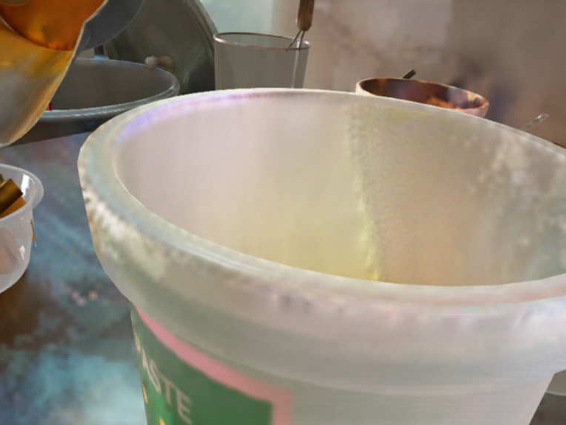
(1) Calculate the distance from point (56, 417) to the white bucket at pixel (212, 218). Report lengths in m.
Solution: 0.150
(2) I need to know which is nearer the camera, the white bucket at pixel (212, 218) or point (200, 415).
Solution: point (200, 415)
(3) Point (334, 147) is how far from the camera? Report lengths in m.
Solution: 0.305
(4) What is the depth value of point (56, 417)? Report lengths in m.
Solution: 0.295
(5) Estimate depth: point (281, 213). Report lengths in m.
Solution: 0.318
